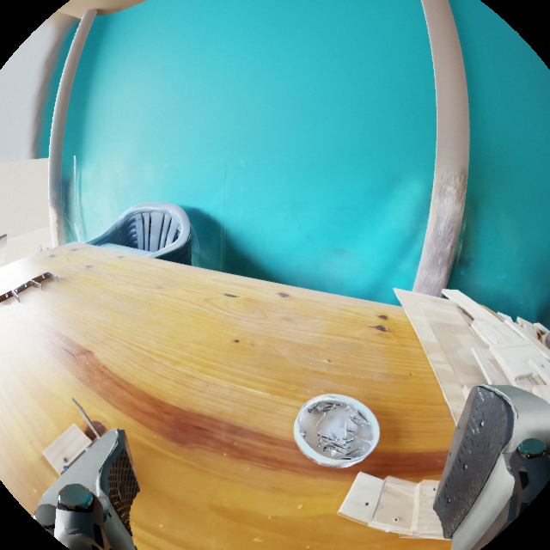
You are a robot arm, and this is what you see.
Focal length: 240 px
Query: Of the pale wooden board at pixel column 516, row 363 and the wooden offcut at pixel column 365, row 483, which do my fingertips lie closer to?
Result: Closer one's the wooden offcut.
Query: how far r the fingers from the point at column 449, row 394
Give it in cm.
Result: 30.8 centimeters away.
Query: For alignment with the point at column 377, row 482, how should the TCP move across and up or down in its own frame? Give it in cm.
Result: 8.3 centimeters to the right and 11.7 centimeters down, then it's aligned.
Query: In a straight line, how far is the point at column 347, row 451 from the fingertips? Give it in cm.
Result: Estimated at 16.4 centimeters.
Query: By how much should the gripper move forward to bring its tips level with the point at column 377, row 482? Give it in cm.
Result: Looks like 6.8 centimeters.
